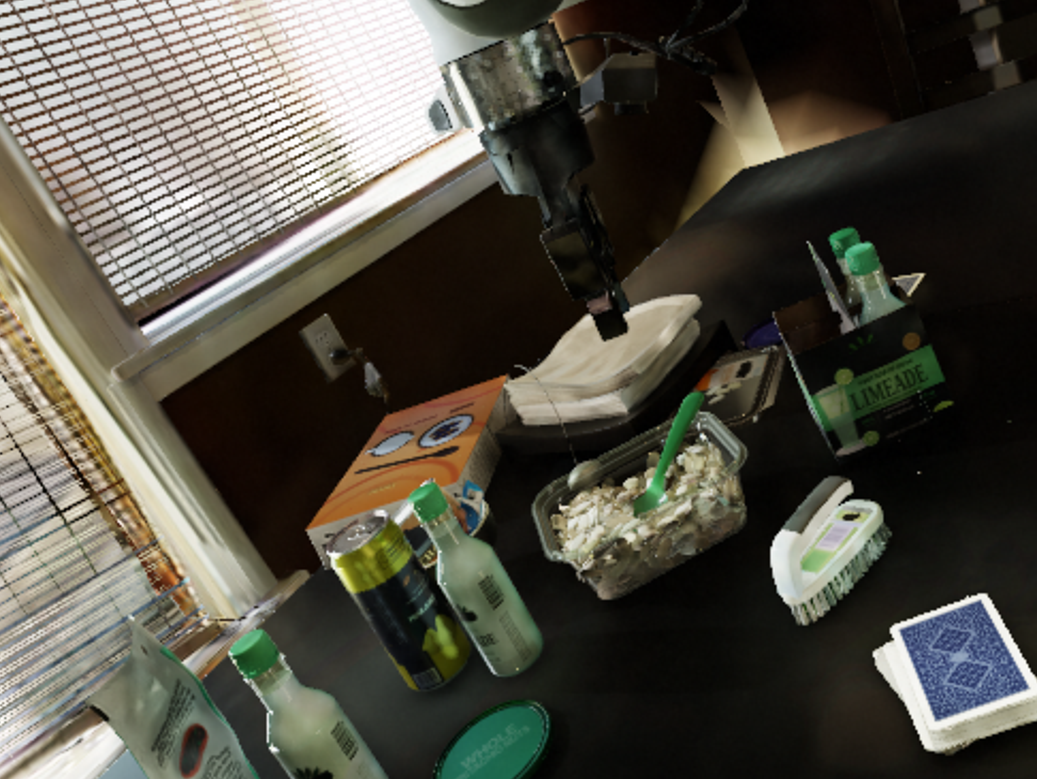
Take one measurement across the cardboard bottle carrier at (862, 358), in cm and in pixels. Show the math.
Physical size ≈ 17.0 cm
Edge pixels: (824, 264), (896, 441)
Size in the image = sqrt((896 - 824)^2 + (441 - 264)^2) = 191 px
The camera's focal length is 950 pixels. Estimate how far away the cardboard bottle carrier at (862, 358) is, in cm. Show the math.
Distance = focal length * physical size / size in the image = 950 * 17.0 / 191 = 84.6 cm
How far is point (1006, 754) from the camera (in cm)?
50.0
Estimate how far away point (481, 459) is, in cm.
110.7
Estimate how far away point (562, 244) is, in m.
0.646
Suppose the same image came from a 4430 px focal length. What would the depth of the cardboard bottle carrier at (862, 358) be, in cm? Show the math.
Distance = focal length * physical size / size in the image = 4430 * 17.0 / 191 = 394.3 cm
